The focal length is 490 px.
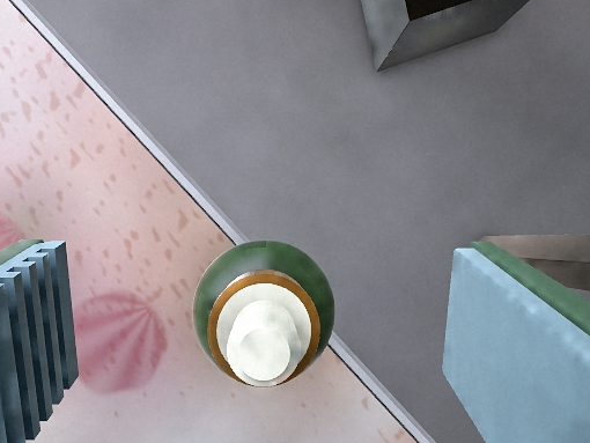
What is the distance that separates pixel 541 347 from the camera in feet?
0.176

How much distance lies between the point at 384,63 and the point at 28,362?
592 mm

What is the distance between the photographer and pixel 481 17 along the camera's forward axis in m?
0.556

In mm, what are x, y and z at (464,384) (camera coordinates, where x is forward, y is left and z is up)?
(75, -26, -25)

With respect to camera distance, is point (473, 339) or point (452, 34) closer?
point (473, 339)

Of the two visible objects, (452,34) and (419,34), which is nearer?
(419,34)

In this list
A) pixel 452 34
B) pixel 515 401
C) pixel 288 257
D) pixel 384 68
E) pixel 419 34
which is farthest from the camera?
pixel 384 68

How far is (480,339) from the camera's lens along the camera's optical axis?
6.9 cm

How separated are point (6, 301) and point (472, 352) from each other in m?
0.064

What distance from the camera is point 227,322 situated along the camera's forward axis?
0.082 metres

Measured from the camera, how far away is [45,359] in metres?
0.070

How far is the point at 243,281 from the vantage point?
8.3 cm

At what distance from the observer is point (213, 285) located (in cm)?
10.0

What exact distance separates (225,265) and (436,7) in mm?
468

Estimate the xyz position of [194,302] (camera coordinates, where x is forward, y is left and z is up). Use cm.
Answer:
(10.3, 2.1, -1.7)

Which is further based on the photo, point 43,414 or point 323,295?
point 323,295

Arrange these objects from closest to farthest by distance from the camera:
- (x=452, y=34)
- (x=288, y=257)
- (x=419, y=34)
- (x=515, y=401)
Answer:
(x=515, y=401)
(x=288, y=257)
(x=419, y=34)
(x=452, y=34)

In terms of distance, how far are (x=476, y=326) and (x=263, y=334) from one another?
31 mm

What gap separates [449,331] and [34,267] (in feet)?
0.212

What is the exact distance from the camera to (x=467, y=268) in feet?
0.242

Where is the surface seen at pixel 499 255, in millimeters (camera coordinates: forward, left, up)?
(73, -31, -5)

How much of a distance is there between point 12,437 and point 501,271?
0.069 m

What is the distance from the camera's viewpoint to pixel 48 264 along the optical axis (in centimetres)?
7.1
